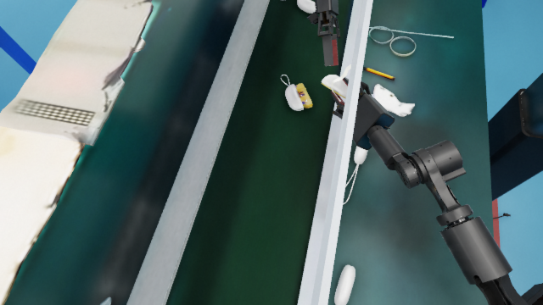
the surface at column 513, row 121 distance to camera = 93 cm
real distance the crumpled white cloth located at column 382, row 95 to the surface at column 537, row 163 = 49 cm
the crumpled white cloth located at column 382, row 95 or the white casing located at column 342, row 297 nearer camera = The white casing
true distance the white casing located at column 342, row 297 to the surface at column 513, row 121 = 69 cm
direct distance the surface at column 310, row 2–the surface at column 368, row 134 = 67 cm
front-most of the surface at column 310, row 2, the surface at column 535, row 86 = The surface at column 535, row 86
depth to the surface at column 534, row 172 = 102 cm
